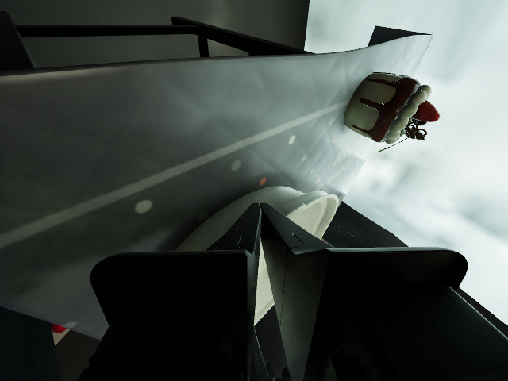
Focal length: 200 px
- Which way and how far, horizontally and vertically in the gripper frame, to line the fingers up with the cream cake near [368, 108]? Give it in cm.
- 11.5 centimetres to the right, 5.2 centimetres up.
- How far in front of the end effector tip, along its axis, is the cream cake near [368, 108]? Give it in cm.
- Approximately 10.9 centimetres.
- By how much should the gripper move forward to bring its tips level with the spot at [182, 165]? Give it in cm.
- Approximately 1.1 centimetres.
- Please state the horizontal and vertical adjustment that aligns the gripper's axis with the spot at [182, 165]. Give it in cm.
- 4.3 centimetres to the left, 2.4 centimetres up.
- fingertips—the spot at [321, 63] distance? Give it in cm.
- Approximately 11.8 centimetres.
